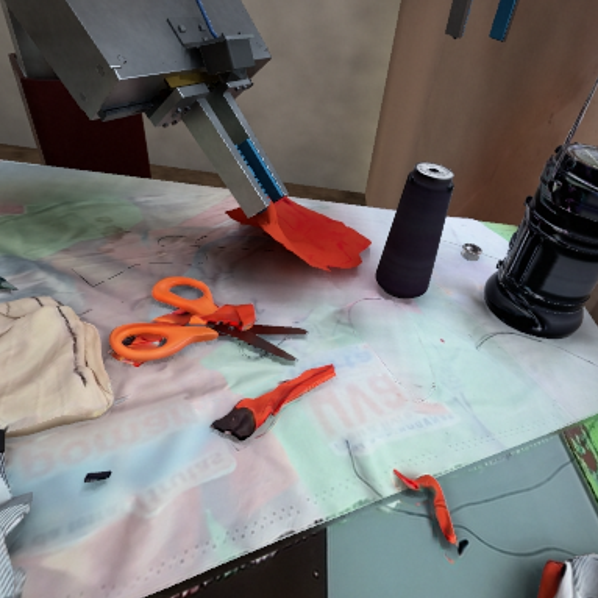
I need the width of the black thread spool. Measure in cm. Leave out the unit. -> 4.2
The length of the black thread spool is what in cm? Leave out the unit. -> 11.6
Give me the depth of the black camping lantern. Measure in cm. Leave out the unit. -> 35.1
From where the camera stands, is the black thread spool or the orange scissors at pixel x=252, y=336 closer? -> orange scissors
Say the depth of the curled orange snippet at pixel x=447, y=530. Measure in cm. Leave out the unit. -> 23.0
